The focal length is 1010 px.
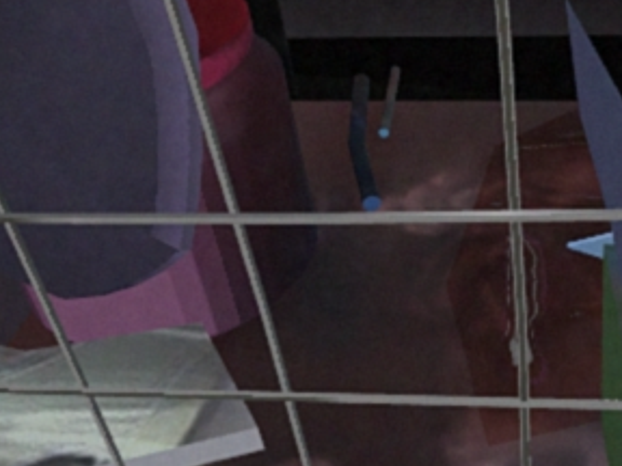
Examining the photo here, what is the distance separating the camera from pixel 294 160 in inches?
19.34

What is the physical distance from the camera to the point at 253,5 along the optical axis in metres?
1.016

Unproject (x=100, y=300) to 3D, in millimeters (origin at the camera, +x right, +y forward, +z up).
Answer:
(-93, 468, -31)

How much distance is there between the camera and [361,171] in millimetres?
564

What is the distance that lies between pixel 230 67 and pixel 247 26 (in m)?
0.026

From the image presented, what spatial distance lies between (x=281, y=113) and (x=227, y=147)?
41mm

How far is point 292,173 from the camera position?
48.8 centimetres

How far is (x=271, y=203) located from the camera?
0.473 meters

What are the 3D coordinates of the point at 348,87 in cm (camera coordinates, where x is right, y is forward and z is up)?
(5.2, 138.0, 19.7)

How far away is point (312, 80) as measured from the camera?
55.54 inches

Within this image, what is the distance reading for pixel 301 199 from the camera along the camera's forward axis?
0.501 meters

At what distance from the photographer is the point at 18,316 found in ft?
1.718

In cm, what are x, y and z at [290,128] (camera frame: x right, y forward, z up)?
(-0.9, 48.6, 4.9)

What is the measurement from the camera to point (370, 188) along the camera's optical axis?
54.9cm
